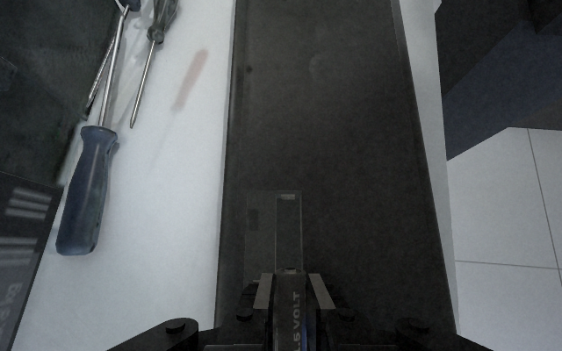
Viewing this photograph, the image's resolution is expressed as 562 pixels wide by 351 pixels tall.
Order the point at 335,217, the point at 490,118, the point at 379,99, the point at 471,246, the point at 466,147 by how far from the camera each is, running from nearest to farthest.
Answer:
the point at 335,217
the point at 379,99
the point at 490,118
the point at 466,147
the point at 471,246

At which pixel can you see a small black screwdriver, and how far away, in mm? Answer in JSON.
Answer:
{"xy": [157, 31], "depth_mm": 213}

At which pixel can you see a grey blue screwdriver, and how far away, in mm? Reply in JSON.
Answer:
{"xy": [90, 96], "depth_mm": 201}

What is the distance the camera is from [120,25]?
0.207m

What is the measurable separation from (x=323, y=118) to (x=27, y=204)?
193 mm

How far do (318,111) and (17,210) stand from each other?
0.193m

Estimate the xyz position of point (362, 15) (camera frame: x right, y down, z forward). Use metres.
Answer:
(0.060, -0.119, 0.188)

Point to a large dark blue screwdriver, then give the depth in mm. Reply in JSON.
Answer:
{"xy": [79, 202], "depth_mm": 163}

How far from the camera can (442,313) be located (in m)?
0.131

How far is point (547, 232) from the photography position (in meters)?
0.940

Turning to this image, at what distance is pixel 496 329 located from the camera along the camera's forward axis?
85.4 cm

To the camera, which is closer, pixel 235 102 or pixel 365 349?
pixel 365 349

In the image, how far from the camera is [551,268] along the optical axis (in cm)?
90.5

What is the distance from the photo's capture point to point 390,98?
0.551 ft

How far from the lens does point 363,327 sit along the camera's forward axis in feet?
0.227

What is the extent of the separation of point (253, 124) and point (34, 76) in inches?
5.33

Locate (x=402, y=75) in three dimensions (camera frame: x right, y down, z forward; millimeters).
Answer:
(83, -68, 173)

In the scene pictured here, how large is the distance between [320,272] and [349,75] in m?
0.128

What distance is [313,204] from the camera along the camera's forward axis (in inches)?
5.85

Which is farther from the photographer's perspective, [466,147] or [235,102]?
[466,147]
